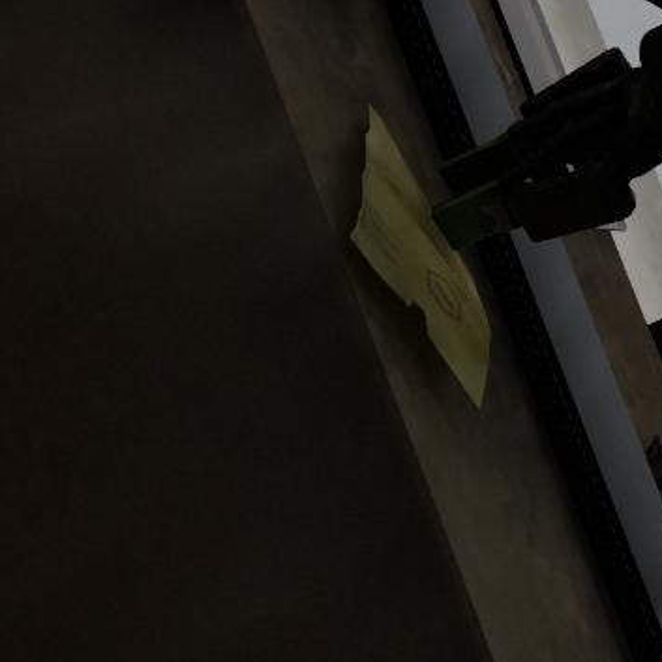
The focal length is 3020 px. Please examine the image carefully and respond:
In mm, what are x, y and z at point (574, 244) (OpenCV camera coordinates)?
(141, -50, 1749)

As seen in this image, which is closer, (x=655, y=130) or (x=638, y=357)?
(x=655, y=130)

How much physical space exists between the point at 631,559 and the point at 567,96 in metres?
0.24

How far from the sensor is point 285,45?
1.44 metres

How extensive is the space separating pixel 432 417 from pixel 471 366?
3.5 cm

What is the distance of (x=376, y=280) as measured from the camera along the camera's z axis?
1.42 m

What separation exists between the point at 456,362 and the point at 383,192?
0.09 m

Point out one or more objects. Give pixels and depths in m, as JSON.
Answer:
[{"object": "long brown strip", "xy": [539, 57], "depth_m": 1.818}, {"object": "yellow sheet", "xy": [398, 199], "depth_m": 1.445}]

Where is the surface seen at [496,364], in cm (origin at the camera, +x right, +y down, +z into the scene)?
(8.4, 1.7, 153.5)

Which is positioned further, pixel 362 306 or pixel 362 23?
pixel 362 23

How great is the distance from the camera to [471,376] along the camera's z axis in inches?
56.40

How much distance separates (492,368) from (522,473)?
58 mm

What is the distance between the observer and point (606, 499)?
1549mm

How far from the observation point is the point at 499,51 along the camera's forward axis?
1767mm

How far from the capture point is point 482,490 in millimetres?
1443

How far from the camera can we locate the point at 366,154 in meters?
1.44

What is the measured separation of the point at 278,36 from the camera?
1.44 meters
